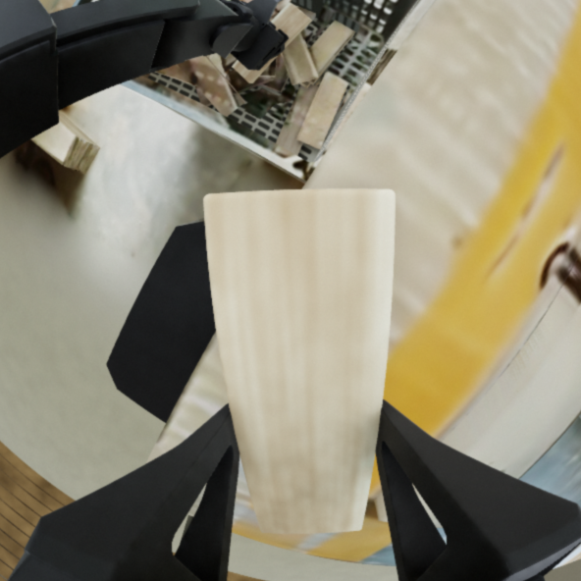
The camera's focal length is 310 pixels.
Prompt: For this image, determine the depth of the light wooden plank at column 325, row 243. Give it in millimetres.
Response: About 74 mm

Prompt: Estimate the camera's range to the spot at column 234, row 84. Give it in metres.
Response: About 0.492 m

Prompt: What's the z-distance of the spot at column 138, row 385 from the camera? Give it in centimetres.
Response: About 80.2 cm

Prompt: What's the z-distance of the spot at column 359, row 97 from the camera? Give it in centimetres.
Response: About 29.5 cm

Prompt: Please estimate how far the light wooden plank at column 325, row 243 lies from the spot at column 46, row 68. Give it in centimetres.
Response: About 21.7 cm

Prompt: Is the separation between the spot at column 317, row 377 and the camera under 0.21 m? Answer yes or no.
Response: Yes

